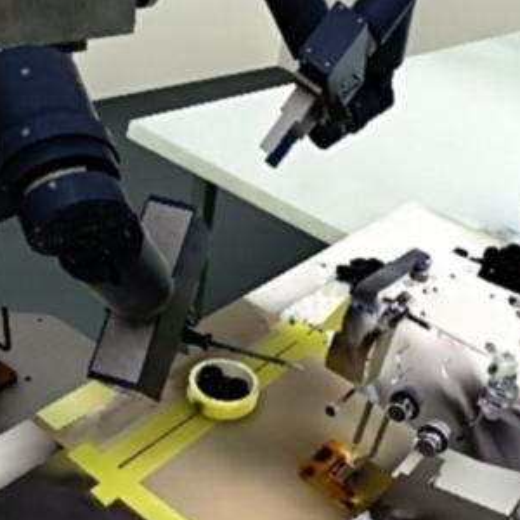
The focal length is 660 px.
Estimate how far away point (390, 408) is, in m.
0.59
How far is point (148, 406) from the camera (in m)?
0.79
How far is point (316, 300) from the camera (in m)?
1.04
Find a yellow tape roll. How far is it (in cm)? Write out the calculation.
Position in the image: (238, 406)
Edge pixels: (187, 389), (257, 389)
Apparent span = 257 − 187 = 70 px
True span ≈ 8.6 cm
Distance = focal length × true span / apparent span = 660 × 8.6 / 70 = 81.1 cm
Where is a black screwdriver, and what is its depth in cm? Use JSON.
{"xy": [189, 335], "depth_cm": 68.6}
